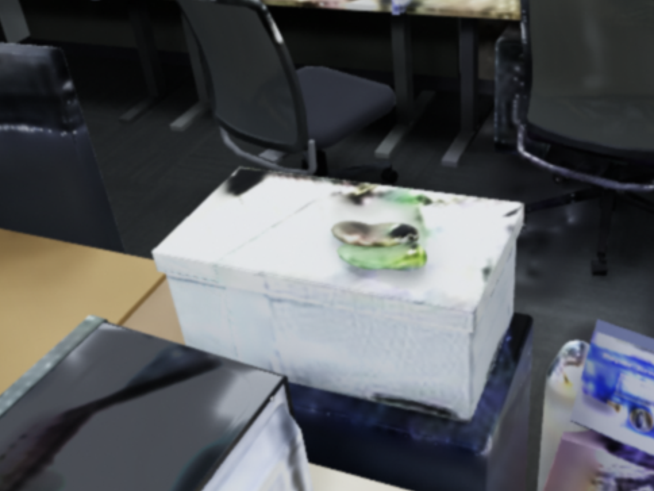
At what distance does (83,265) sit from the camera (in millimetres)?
1793

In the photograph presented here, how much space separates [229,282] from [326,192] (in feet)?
0.821

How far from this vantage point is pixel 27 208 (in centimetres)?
193.3

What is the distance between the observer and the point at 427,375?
1235 mm

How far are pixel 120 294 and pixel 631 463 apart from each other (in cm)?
106.7

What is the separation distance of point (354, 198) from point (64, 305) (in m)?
0.685

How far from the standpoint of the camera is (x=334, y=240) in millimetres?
1291

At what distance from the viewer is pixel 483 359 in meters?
1.270

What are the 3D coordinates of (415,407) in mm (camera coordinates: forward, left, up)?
(1286, -141, -258)

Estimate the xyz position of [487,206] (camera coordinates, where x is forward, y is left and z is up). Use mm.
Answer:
(1320, -261, 64)

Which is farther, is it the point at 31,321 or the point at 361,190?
the point at 31,321

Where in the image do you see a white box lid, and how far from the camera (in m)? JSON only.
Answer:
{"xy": [472, 236], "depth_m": 1.257}

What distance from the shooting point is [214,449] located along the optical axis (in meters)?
0.840

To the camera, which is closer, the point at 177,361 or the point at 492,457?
the point at 177,361

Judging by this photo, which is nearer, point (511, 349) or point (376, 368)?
point (376, 368)

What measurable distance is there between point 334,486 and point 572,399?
0.727 metres

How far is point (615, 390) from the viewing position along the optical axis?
4.894 feet

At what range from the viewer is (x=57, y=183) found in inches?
72.22
